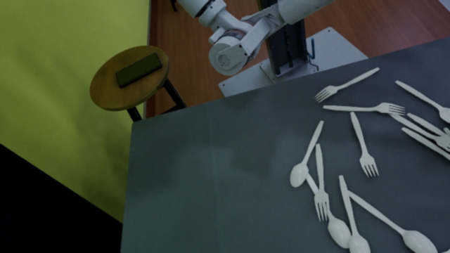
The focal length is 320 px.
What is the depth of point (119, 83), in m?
1.106
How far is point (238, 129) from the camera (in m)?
0.780
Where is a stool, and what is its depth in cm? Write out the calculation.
Position in the image: (131, 95)
Opposite edges: (90, 96), (167, 75)
Apparent size = √((167 - 90)² + (96 - 75)²) = 80 px
Actual size ≈ 28.6 cm
Distance from the camera = focal length × actual size / apparent size = 320 × 28.6 / 80 = 114.4 cm
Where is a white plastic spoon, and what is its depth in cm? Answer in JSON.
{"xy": [362, 246], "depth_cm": 54.7}
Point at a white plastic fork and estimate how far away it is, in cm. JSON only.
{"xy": [335, 88], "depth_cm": 75.8}
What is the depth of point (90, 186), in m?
1.168
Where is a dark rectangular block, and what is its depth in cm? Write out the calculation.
Position in the image: (145, 62)
Opposite edges: (117, 81), (160, 59)
Apparent size = √((160 - 117)² + (81 - 59)²) = 48 px
Actual size ≈ 16.8 cm
Distance from the camera = focal length × actual size / apparent size = 320 × 16.8 / 48 = 112.0 cm
